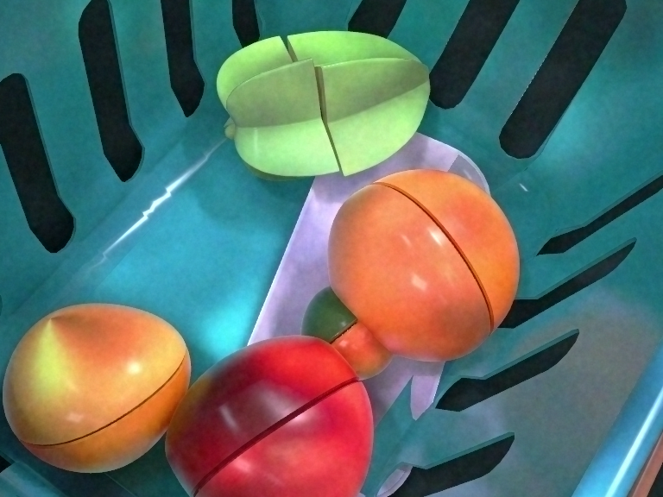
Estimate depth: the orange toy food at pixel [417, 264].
Somewhere near 28.3 centimeters.
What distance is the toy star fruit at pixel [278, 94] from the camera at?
That's 31.7 centimeters.
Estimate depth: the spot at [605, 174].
It's about 33.7 centimeters away.
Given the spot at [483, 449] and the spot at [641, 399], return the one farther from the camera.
Farther: the spot at [483, 449]
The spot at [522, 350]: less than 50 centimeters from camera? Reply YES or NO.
YES
